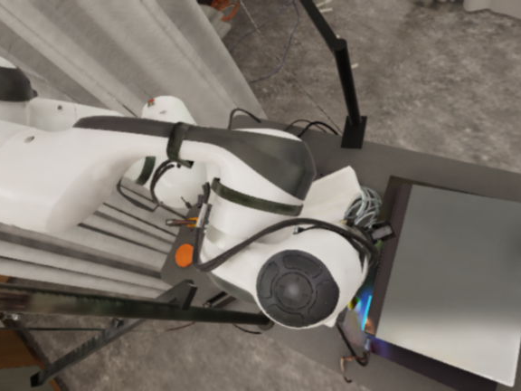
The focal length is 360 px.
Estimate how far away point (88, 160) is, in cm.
35.6
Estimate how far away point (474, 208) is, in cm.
73.7
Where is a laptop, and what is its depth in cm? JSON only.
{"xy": [472, 273], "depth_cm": 70.0}
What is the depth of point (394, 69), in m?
2.096
